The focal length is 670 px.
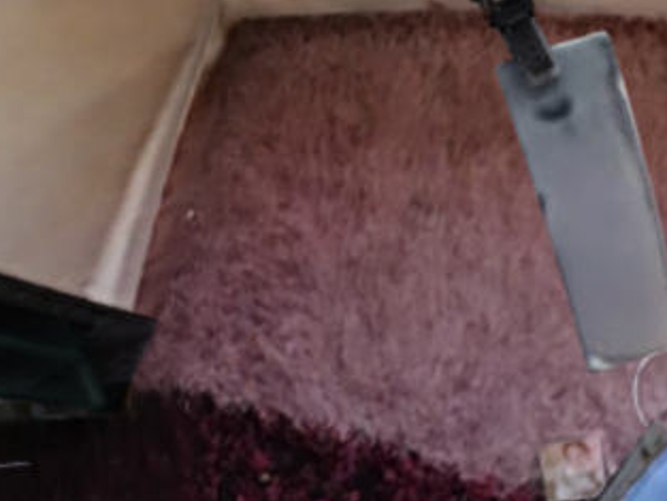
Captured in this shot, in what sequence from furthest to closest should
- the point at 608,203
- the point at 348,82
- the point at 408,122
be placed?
the point at 348,82
the point at 408,122
the point at 608,203

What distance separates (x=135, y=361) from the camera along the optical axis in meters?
1.214

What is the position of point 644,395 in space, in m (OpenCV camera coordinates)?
(0.427, 0.205, 0.843)

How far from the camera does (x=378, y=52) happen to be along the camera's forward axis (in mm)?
1168

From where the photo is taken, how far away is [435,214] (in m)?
1.044

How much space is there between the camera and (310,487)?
1.021 meters

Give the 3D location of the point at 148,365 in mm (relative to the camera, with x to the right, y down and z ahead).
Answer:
(-350, 214, 1214)

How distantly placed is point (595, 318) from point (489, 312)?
1.770 feet

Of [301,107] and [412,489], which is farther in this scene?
[301,107]

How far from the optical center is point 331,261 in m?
1.102

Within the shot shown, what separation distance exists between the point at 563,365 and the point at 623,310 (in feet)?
1.661

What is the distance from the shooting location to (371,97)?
114.9 centimetres

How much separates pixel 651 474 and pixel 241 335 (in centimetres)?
84.1

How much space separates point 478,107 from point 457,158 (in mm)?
95

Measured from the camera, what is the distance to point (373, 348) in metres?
1.033

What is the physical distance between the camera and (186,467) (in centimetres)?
112.7

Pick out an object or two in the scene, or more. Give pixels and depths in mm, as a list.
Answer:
- small square tile (567, 472): 854 mm

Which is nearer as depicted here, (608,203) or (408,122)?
(608,203)
